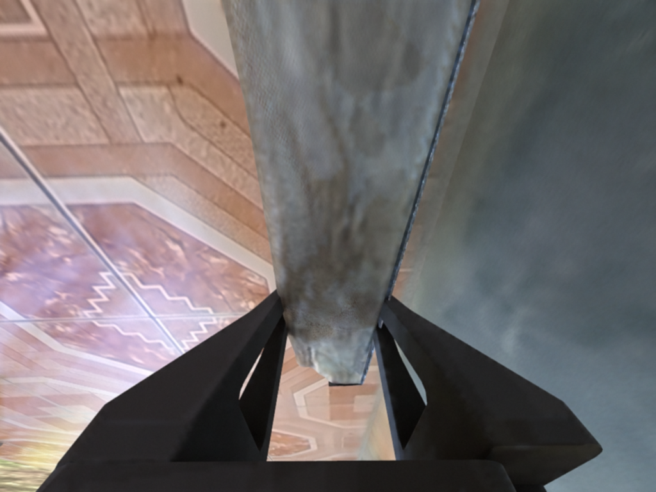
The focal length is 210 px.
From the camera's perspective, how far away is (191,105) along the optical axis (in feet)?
0.414

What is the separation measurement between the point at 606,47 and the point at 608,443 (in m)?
0.144

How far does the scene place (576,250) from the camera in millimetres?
84

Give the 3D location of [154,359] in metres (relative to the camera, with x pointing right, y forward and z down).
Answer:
(-0.250, 0.299, 0.163)

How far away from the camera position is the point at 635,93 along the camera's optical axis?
2.62 inches

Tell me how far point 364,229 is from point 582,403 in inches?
4.73

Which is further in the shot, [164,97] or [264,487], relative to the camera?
[164,97]

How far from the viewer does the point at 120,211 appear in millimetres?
164

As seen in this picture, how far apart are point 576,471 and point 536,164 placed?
0.135 metres

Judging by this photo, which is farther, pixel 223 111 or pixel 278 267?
pixel 223 111

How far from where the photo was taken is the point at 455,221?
0.155 metres

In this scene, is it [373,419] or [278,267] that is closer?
[278,267]

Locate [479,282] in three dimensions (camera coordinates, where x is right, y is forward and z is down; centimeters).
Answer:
(10.0, 13.6, 2.4)

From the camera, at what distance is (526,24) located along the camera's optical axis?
9.7cm

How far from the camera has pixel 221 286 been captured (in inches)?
8.53

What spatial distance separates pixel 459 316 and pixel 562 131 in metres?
0.125

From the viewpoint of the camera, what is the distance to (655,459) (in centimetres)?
6.7
